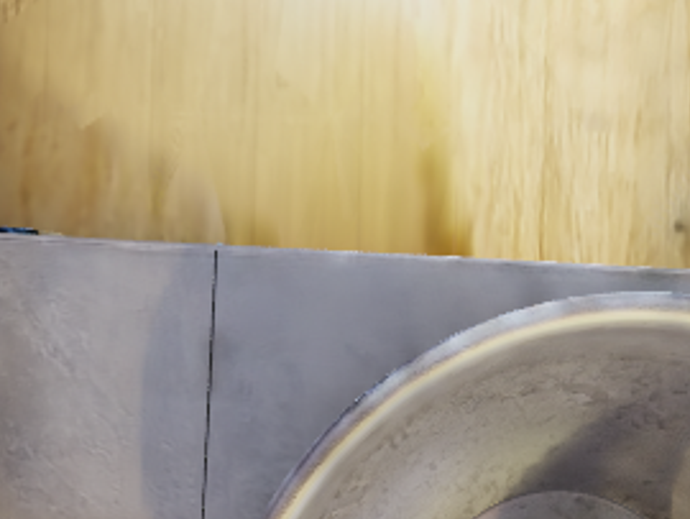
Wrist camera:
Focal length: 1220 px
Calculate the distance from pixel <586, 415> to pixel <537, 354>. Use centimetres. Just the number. 3.9
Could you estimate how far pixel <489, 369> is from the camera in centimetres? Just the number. 31.1
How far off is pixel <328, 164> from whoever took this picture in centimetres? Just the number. 110.6
